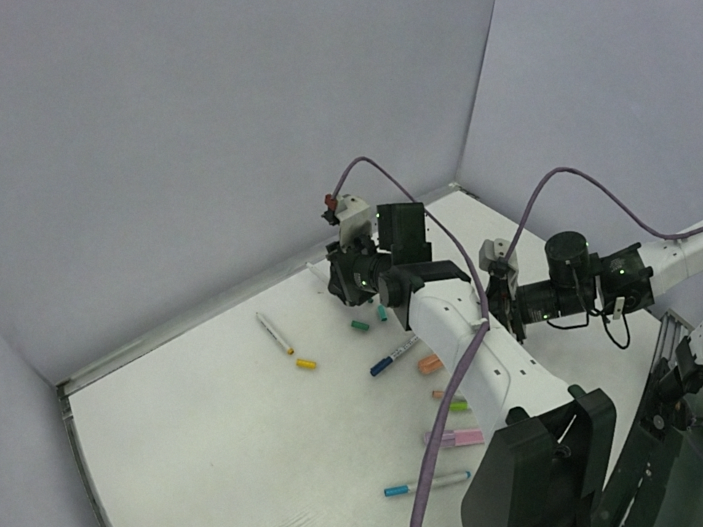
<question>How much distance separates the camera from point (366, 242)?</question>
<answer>476 mm</answer>
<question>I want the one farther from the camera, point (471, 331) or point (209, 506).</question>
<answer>Point (209, 506)</answer>
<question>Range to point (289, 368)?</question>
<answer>547 mm</answer>
